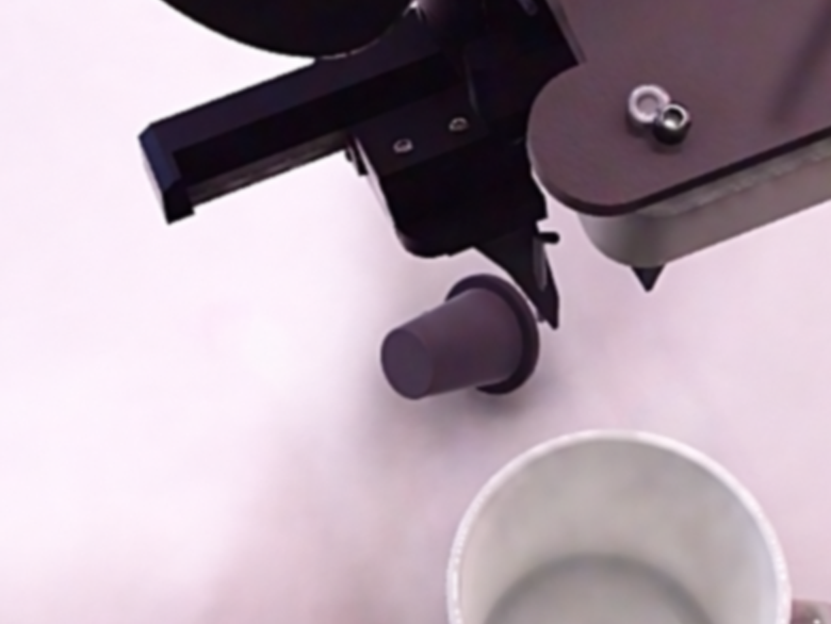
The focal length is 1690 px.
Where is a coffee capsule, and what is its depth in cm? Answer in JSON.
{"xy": [483, 349], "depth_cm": 49.2}
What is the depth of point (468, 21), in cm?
29.4
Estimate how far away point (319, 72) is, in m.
0.32
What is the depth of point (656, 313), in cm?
53.5
